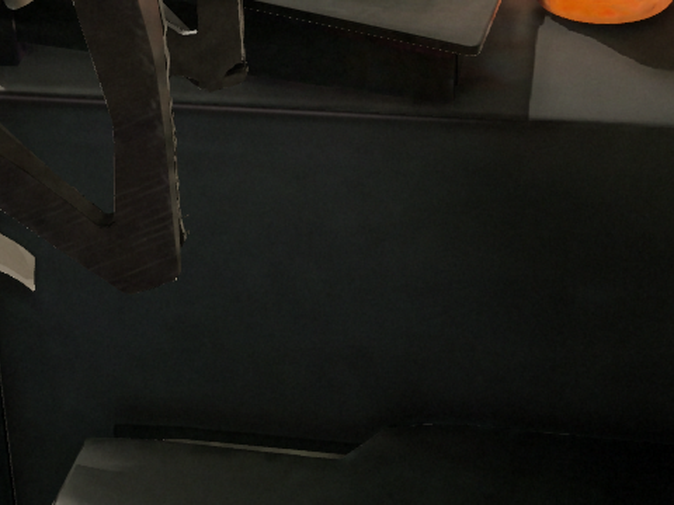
Tell me the distance from the camera to the surface at (437, 219). I need it in millimeters. Leave out the unit. 728
How far does the surface at (577, 465) lie from the point of view of this shot, in millimeters? Leave out the unit. 747
From the camera, how far is the surface at (381, 497), in millimeters? Leave out the unit. 734
what is distance of the surface at (339, 171) to the camera
I need it in millimeters. Leave out the unit. 724
From the camera, how far is the surface at (486, 453), in millimeters? Leave out the unit. 754
What's the camera's distance to the surface at (395, 142), in millimeters? Leave out the unit. 715
What's the depth to the surface at (447, 3), in millimeters? Leave out the unit. 722
